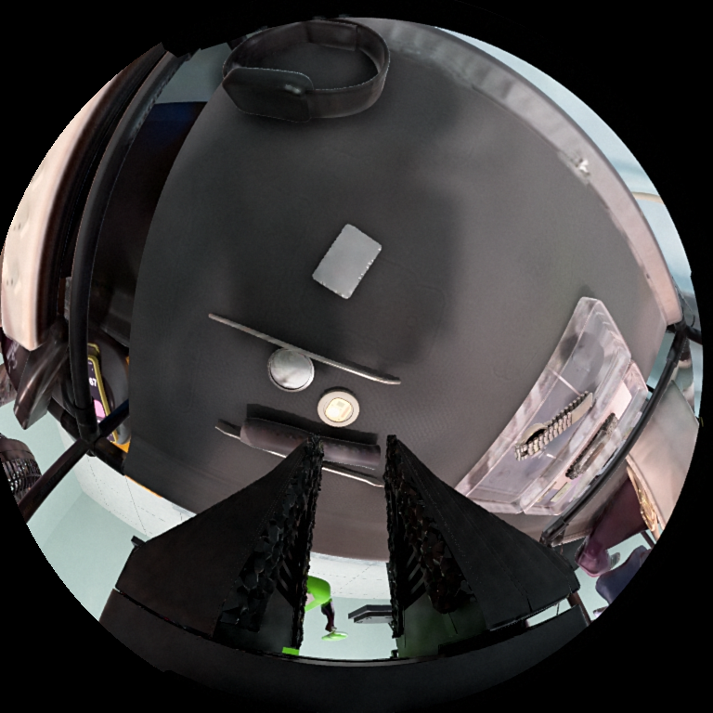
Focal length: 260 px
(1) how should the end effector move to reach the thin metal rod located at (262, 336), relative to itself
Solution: Left by 4.5 cm; up by 3.3 cm; forward by 3.8 cm
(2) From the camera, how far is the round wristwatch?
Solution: 14.2 cm
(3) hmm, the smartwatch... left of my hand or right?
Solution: Left
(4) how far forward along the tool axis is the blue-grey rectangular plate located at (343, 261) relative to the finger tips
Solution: 4.3 cm
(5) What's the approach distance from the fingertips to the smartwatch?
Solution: 2.2 cm
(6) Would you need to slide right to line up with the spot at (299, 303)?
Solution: No
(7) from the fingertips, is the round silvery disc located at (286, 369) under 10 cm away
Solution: Yes
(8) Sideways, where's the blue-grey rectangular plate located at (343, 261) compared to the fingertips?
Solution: Left by 0.5 cm
